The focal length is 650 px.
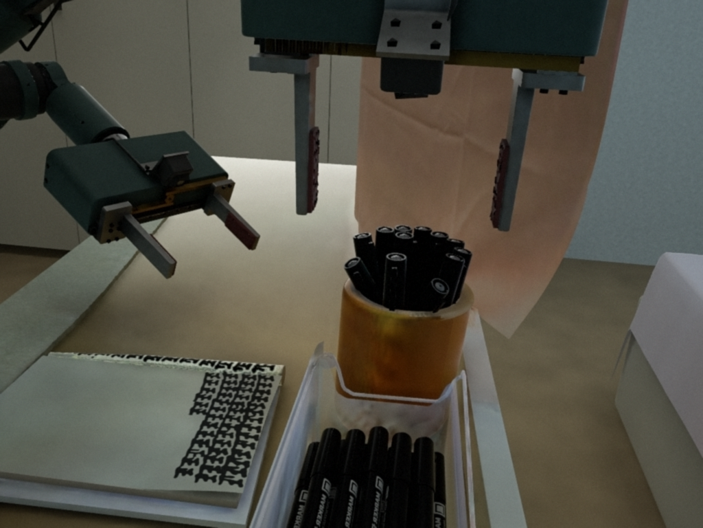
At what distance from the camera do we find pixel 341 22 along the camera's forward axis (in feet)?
0.89

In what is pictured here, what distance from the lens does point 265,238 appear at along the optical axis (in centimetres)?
87.3

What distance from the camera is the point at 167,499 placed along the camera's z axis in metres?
0.41

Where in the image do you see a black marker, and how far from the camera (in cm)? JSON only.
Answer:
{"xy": [425, 500], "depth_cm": 39.5}

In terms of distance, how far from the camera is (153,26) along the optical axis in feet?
7.39

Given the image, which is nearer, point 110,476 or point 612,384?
point 110,476

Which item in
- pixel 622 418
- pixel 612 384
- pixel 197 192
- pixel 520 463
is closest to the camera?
pixel 197 192

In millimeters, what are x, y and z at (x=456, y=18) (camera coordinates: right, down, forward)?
(43, -100, 266)

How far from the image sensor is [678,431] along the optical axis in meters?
1.41

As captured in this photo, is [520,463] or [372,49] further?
[520,463]

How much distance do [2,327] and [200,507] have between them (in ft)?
1.05

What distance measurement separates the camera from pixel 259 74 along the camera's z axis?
7.440ft

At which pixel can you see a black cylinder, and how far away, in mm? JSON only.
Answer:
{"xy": [423, 453], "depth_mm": 431}

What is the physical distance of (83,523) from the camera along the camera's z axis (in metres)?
0.40

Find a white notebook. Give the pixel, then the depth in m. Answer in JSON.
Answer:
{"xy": [155, 430], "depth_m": 0.466}

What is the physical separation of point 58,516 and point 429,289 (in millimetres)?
276

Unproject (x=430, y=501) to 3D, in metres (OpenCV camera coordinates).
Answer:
(0.048, 0.144, 0.396)

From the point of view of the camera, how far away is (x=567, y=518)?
1458mm

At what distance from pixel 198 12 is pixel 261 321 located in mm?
1859

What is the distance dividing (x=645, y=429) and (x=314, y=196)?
1.54m
